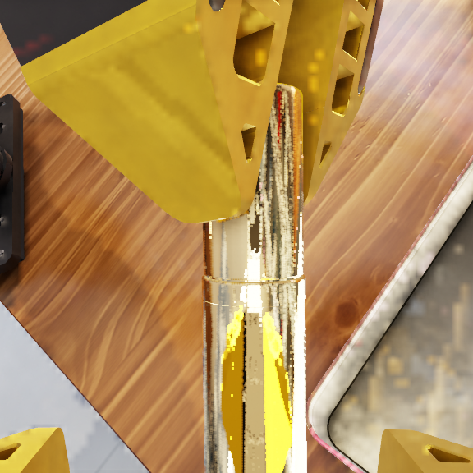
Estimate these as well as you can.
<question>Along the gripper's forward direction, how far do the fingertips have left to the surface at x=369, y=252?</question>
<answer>Approx. 8.3 inches.</answer>
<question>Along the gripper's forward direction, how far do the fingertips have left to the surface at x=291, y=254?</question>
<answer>Approx. 0.6 inches.</answer>
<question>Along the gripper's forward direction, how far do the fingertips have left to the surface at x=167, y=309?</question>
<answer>Approx. 8.8 inches.</answer>
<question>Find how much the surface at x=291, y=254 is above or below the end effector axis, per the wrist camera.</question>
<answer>Up 1.2 inches.</answer>
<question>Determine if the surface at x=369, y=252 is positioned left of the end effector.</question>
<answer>No.</answer>
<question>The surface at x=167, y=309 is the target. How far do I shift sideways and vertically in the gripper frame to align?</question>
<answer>Left 1.4 inches and down 4.2 inches.</answer>
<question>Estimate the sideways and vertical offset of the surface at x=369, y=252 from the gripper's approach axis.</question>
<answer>Right 3.6 inches and down 2.2 inches.</answer>
